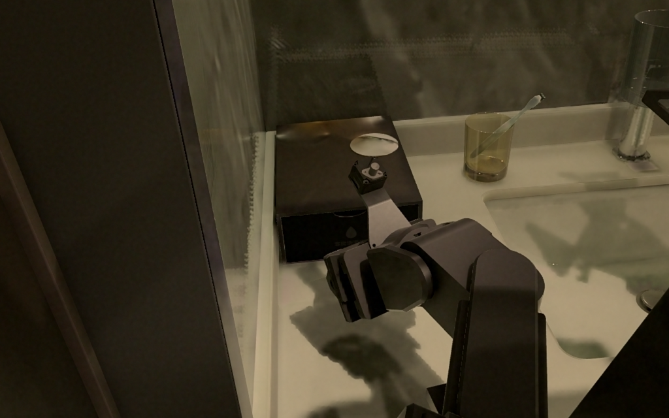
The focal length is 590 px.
how far away is the toothbrush seen at (534, 101) from the camera in this shot
Answer in a sentence. In camera coordinates, the toothbrush seen at (534, 101) has a depth of 78.9 cm.
the depth at the silver disc seen at (378, 140)? Answer in a sentence. The silver disc seen at (378, 140) sits 85.5 cm from the camera.
Can you tell how far the tap seen at (634, 140) is from the camera? Answer in a sentence. The depth of the tap seen at (634, 140) is 90.6 cm.
